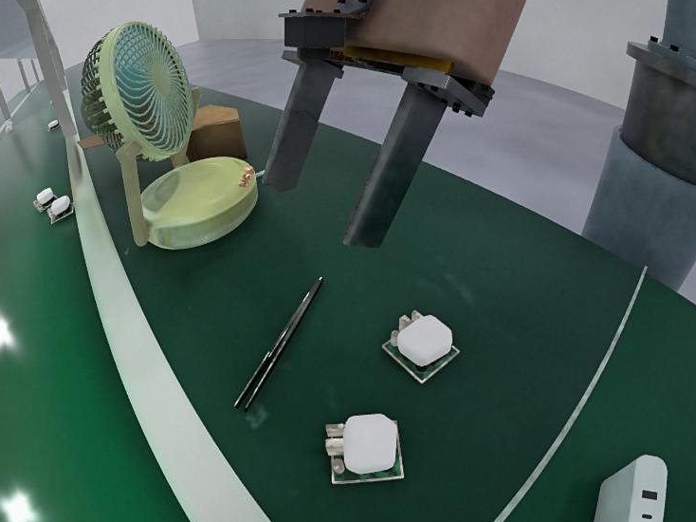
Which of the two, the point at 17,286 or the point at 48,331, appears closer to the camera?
the point at 48,331

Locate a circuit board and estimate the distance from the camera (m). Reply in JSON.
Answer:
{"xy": [371, 440], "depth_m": 0.189}

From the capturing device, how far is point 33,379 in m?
0.24

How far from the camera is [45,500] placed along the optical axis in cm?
16.5

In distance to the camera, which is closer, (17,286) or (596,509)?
(596,509)

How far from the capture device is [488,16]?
5.16 inches

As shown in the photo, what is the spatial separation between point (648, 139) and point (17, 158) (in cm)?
140.7

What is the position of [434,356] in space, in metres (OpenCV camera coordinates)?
(0.056, 0.062, 0.233)

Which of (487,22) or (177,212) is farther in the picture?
(177,212)

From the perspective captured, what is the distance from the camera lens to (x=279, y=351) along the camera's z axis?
25.8 centimetres

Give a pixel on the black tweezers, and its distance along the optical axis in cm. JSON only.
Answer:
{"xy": [286, 333], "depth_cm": 27.4}

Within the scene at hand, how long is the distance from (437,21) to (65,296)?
41.5 centimetres

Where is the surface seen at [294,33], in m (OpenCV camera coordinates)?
(-0.026, -0.111, 0.158)

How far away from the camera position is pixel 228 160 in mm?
418

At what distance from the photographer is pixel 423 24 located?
0.14 metres

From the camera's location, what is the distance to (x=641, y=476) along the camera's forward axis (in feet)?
0.43

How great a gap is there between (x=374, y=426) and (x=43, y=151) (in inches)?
42.98

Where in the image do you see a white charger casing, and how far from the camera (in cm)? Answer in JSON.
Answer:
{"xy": [636, 493], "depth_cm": 12.4}

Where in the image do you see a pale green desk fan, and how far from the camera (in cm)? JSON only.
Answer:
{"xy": [174, 215], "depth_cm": 34.1}

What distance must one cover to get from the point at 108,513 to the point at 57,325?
210mm

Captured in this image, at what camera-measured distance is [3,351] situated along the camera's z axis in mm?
265
